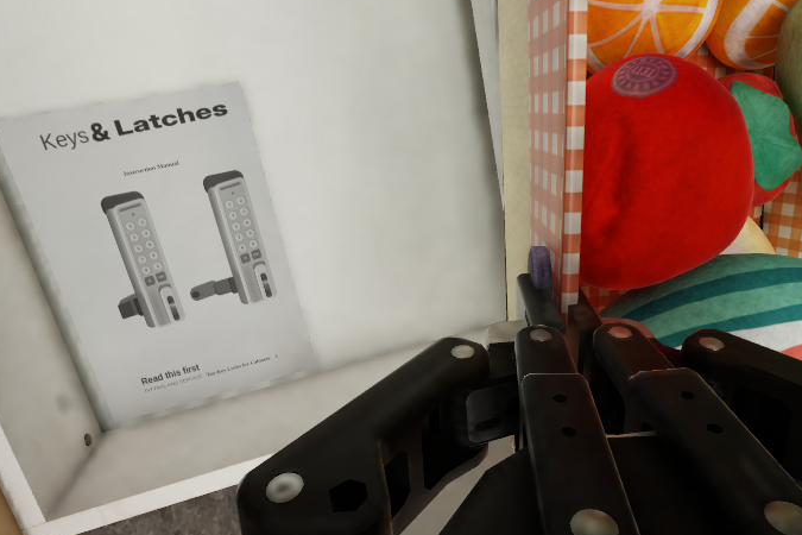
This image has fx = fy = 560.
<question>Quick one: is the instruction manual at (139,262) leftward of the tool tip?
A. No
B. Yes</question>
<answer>B.</answer>
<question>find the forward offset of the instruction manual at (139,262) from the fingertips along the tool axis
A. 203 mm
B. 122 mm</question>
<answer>A.</answer>
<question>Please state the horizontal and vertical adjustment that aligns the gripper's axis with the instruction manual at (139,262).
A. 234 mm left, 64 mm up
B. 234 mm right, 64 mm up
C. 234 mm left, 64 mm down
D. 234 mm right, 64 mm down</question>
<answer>C.</answer>
